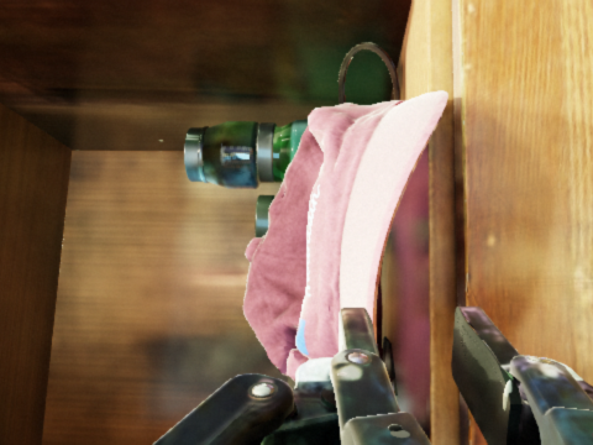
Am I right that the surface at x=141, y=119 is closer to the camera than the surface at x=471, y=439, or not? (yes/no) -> No.
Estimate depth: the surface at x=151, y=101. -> 20.5 inches.
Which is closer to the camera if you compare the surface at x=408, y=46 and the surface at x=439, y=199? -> The surface at x=439, y=199.
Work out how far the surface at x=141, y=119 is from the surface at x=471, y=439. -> 17.4 inches.
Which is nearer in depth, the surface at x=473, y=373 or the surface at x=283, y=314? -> The surface at x=473, y=373.
